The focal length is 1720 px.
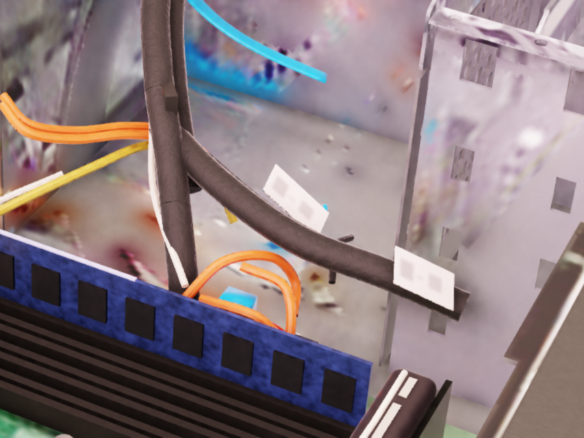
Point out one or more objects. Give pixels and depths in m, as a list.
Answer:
- memory stick (226,347): 0.523 m

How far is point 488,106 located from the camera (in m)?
0.50

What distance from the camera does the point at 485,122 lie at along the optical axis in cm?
50.1

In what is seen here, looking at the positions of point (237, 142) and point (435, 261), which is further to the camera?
point (237, 142)

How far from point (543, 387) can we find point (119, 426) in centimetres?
21.8

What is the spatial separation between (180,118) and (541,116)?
12.3 centimetres

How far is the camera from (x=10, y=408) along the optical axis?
0.52 meters

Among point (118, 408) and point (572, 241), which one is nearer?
point (572, 241)

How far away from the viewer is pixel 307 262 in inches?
24.14

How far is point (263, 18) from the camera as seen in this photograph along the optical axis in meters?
0.68

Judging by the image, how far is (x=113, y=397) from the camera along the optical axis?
52.1 cm

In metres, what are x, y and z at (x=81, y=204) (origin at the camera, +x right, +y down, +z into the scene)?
(-0.077, -0.005, 0.632)

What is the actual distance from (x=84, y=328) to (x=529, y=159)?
0.497 ft

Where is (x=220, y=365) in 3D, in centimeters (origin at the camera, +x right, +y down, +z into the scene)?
(-2.2, 4.5, 52.9)

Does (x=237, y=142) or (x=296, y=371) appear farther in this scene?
(x=237, y=142)

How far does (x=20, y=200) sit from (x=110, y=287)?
0.04m

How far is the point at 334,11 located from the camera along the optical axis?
2.170ft

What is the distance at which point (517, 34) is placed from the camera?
47.9cm
